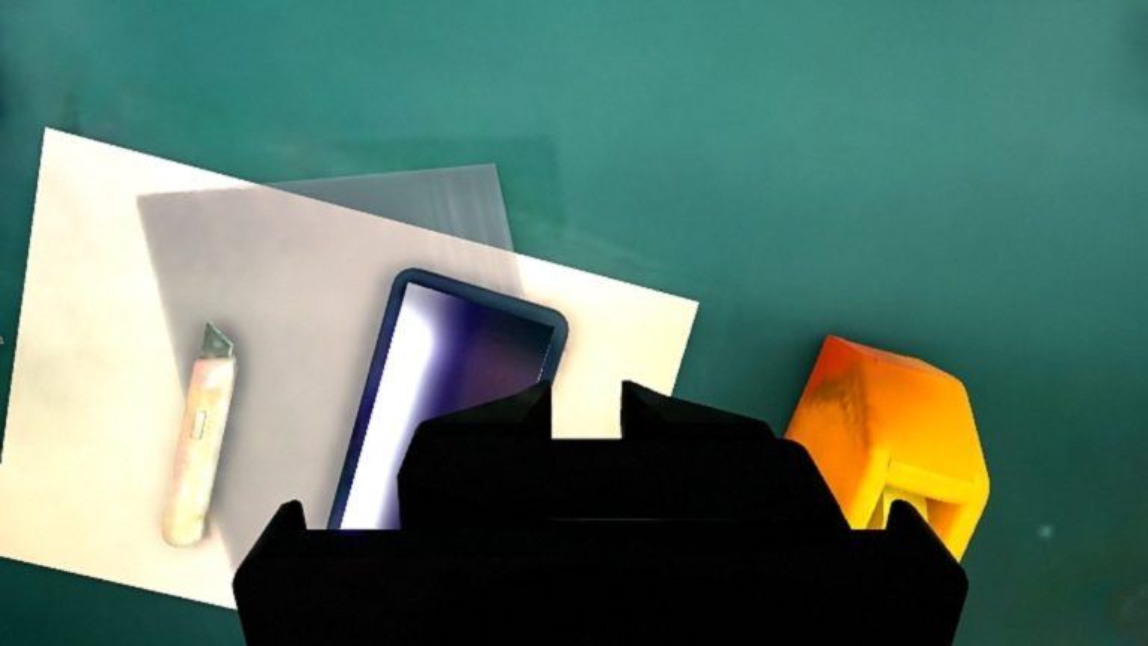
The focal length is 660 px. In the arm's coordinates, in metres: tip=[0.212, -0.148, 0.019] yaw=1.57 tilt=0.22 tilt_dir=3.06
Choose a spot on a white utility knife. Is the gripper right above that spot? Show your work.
White utility knife: at (208, 411)
Going straight down, the gripper lands at: (577, 328)
Offset right in the image ~ -0.168 m
Offset up in the image ~ -0.035 m
Image right, in the arm's axes = (cos(yaw), sin(yaw)) = (cos(1.57), sin(1.57)) = (0.001, 1.000)
Image up, in the arm's axes = (-sin(yaw), cos(yaw)) = (-1.000, 0.001)
Move = offset right * image right + offset up * image up = -0.168 * (0.001, 1.000) + (-0.035) * (-1.000, 0.001) = (0.035, -0.168) m
Target = tip + move = (0.212, -0.148) + (0.035, -0.168) = (0.247, -0.316) m
Distance to move = sqrt(0.035**2 + (-0.168)**2) = 0.172 m
Lined up (within 0.02 m)? 0.172 >= 0.02, so no
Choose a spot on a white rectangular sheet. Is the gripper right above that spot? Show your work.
White rectangular sheet: at (85, 220)
Going straight down, the gripper lands at: (577, 328)
Offset right in the image ~ -0.221 m
Offset up in the image ~ 0.051 m
Image right, in the arm's axes = (cos(yaw), sin(yaw)) = (cos(1.57), sin(1.57)) = (0.001, 1.000)
Image up, in the arm's axes = (-sin(yaw), cos(yaw)) = (-1.000, 0.001)
Move = offset right * image right + offset up * image up = -0.221 * (0.001, 1.000) + 0.051 * (-1.000, 0.001) = (-0.051, -0.221) m
Target = tip + move = (0.212, -0.148) + (-0.051, -0.221) = (0.161, -0.369) m
Distance to move = sqrt((-0.051)**2 + (-0.221)**2) = 0.227 m
Lined up (within 0.02 m)? 0.227 >= 0.02, so no
